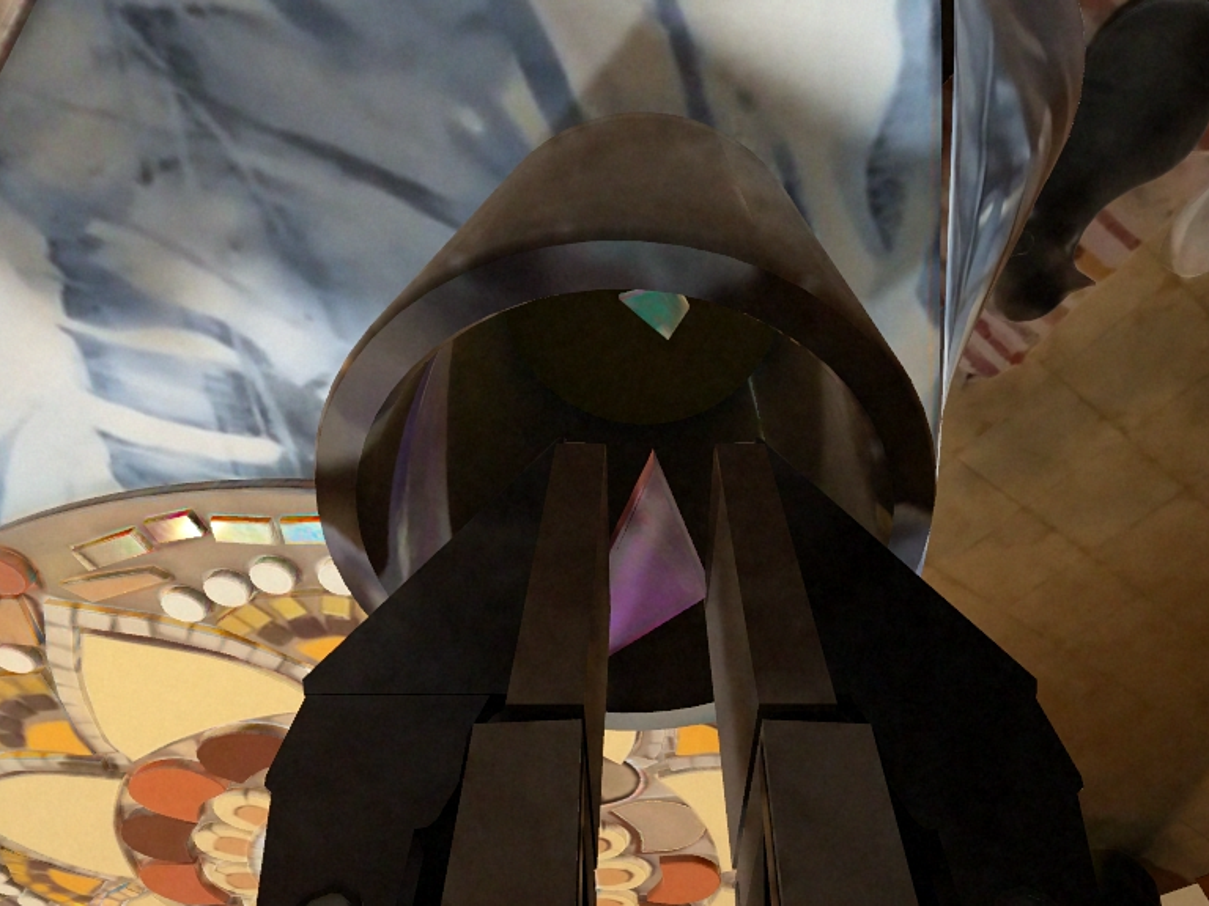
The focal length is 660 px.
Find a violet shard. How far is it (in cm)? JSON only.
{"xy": [649, 549], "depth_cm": 8.7}
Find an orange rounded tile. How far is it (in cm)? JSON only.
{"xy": [184, 793], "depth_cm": 28.2}
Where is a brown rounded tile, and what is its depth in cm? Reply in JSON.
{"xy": [218, 747], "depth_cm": 26.3}
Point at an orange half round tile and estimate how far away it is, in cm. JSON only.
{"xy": [701, 883], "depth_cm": 33.2}
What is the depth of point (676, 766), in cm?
27.3
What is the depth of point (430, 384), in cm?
10.7
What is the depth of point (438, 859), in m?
0.054
